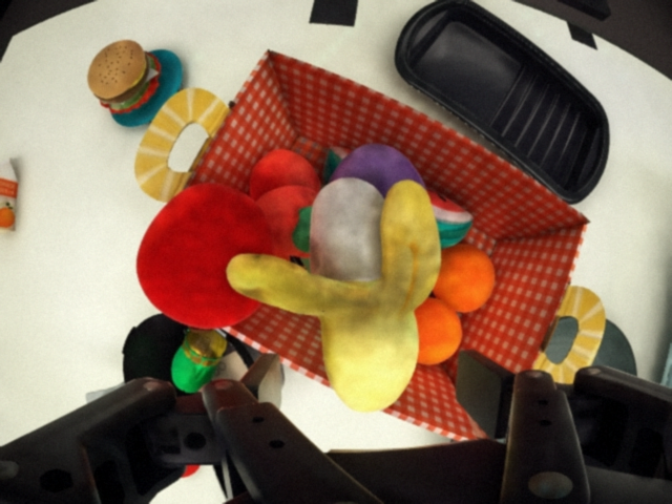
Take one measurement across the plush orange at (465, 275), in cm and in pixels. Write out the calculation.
Physical size ≈ 5.5 cm
Endpoints: (457, 311), (472, 245)
Size in the image = √((472 - 457)² + (311 - 245)²) = 68 px
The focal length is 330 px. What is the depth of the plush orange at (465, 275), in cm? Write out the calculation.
Depth = focal length × physical size / size in the image = 330 × 5.5 / 68 = 26.7 cm
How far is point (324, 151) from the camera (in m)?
0.285
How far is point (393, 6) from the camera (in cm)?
30.2
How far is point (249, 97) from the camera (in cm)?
20.5
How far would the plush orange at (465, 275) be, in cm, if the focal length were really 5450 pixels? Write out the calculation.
Depth = focal length × physical size / size in the image = 5450 × 5.5 / 68 = 440.8 cm
